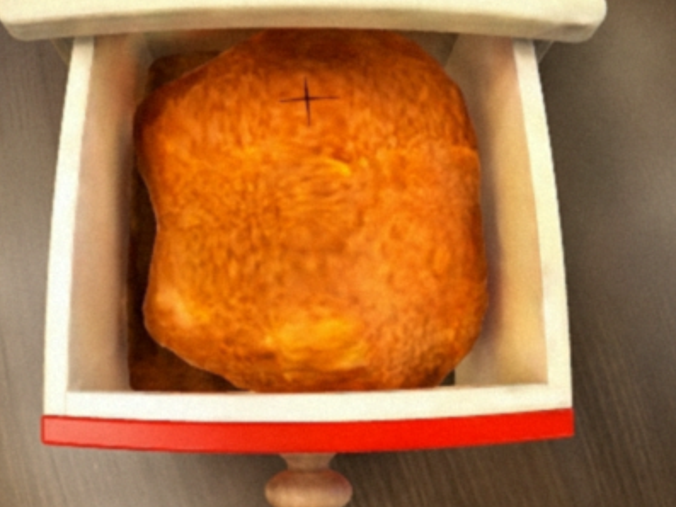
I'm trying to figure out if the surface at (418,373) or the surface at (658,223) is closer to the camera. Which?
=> the surface at (418,373)
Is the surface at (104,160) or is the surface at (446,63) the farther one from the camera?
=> the surface at (446,63)
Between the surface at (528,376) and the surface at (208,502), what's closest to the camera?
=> the surface at (528,376)
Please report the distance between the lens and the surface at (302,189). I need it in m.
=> roughly 0.158 m
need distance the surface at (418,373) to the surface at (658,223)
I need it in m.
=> roughly 0.148 m
